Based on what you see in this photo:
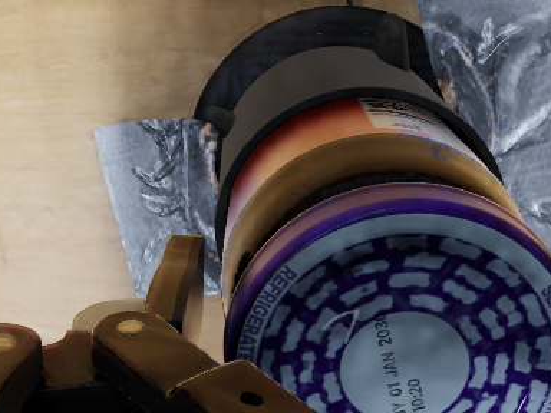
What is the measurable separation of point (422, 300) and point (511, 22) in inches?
5.88

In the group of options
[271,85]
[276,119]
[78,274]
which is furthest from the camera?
[78,274]

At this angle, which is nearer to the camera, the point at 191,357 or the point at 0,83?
the point at 191,357

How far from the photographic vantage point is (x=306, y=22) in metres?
0.240

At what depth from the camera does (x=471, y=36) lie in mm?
245

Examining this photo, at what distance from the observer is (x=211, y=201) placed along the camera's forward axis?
0.257 metres

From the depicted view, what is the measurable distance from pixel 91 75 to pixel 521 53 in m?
0.147

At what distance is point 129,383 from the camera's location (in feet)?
0.332

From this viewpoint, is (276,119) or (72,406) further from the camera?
(276,119)

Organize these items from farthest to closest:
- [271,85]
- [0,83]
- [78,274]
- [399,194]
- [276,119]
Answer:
[78,274], [0,83], [271,85], [276,119], [399,194]

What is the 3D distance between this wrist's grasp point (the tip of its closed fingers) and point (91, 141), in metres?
0.129

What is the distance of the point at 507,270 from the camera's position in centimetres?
12.5

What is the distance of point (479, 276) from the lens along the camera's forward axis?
0.415ft

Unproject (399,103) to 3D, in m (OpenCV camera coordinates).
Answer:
(0.032, -0.026, 0.186)

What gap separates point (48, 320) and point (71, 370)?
17.9 cm

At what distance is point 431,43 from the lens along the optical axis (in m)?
0.241

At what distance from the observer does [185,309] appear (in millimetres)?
125

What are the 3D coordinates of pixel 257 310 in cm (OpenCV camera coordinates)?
(-0.3, 1.8, 12.7)

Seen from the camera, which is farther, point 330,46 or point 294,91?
point 330,46

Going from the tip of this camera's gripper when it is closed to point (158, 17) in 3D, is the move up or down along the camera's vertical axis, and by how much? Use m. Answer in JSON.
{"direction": "up", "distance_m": 0.076}

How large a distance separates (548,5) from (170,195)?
0.145m

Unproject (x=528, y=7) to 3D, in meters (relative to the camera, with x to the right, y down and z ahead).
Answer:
(0.084, -0.066, 0.242)

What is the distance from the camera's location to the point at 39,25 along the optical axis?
24.2 centimetres

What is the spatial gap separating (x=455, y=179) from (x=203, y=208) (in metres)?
0.132

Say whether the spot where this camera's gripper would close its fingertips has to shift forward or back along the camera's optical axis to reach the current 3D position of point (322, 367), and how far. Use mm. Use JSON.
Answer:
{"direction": "back", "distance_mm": 39}

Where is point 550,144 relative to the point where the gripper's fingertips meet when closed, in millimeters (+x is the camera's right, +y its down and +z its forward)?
(72, -36, 86)
